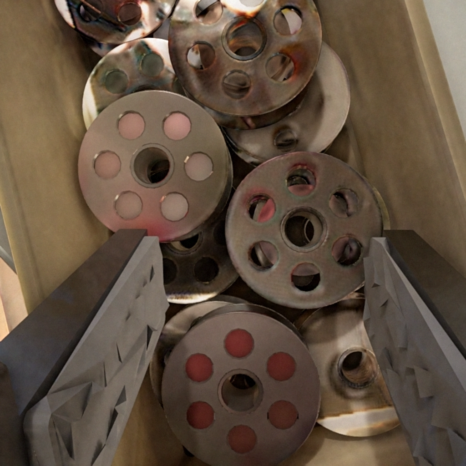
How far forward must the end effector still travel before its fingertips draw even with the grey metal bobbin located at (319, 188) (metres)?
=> approximately 0.010 m
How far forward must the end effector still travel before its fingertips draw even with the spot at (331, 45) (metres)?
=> approximately 0.040 m
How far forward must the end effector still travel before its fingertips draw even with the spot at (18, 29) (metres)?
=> approximately 0.015 m
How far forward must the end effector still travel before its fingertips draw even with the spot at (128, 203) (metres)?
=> approximately 0.009 m
